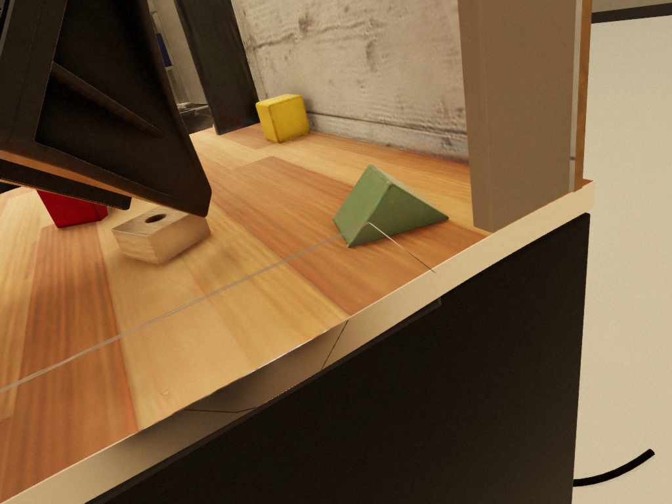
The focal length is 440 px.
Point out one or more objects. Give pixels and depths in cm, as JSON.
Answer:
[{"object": "green block", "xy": [377, 205], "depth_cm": 16.0}, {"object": "wooden block", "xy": [134, 235], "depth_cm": 18.7}, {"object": "yellow cube", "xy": [285, 121], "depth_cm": 33.2}]

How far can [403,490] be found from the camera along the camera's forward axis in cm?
17.1

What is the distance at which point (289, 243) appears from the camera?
18.0 cm

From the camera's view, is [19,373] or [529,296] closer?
[19,373]

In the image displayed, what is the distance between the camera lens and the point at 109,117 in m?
0.142

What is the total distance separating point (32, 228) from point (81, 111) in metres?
0.184

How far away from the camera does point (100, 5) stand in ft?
0.445

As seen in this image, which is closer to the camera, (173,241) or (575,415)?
(173,241)

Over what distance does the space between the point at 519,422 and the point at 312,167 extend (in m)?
0.173

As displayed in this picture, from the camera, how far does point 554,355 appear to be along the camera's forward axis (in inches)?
7.74

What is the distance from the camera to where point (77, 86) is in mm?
121

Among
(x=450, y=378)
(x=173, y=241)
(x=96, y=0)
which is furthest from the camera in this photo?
(x=173, y=241)

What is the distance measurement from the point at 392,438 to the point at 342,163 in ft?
0.514

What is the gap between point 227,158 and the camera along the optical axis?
0.332 m

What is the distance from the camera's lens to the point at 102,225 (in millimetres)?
253

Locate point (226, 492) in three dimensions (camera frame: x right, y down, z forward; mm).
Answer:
(-31, 69, 127)

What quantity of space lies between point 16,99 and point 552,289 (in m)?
0.186

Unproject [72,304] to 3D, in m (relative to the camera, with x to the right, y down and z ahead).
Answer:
(-0.102, 0.021, 0.173)
